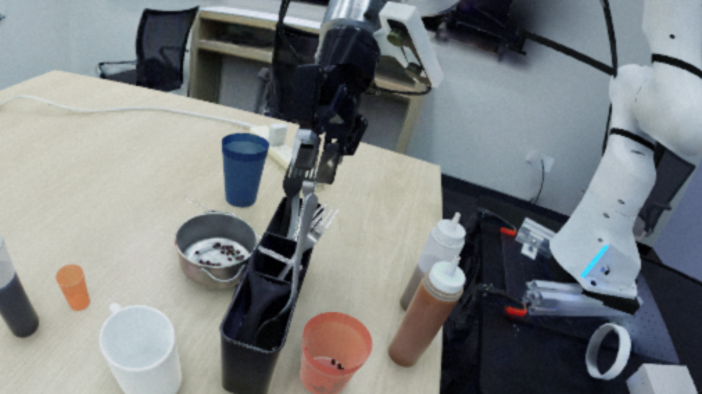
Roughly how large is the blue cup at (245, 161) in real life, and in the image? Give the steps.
Physical size ≈ 13.6 cm
Endpoints: (245, 133), (245, 206)
Apparent size = 206 - 133 = 73 px
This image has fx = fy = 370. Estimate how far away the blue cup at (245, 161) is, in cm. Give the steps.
Depth = focal length × physical size / apparent size = 370 × 13.6 / 73 = 68.9 cm
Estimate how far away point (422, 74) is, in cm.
42.1
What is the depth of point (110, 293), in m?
0.430
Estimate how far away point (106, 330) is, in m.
0.299
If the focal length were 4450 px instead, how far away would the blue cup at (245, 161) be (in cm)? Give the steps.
Depth = focal length × physical size / apparent size = 4450 × 13.6 / 73 = 829.0 cm
